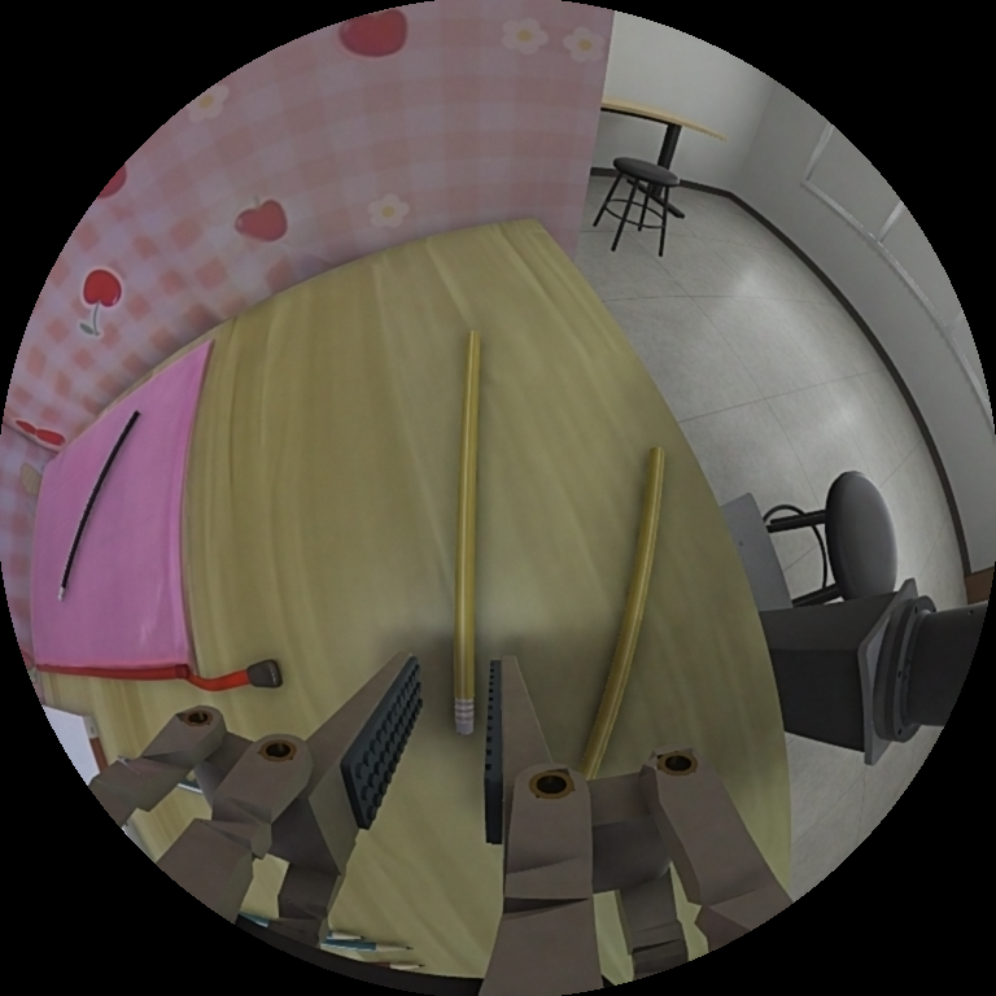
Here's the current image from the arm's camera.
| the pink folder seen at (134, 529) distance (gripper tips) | 23 centimetres. |
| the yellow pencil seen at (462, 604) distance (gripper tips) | 4 centimetres. |
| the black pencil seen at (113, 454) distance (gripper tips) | 31 centimetres. |
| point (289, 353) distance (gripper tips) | 21 centimetres. |
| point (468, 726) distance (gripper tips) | 4 centimetres. |
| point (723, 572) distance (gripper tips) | 13 centimetres. |
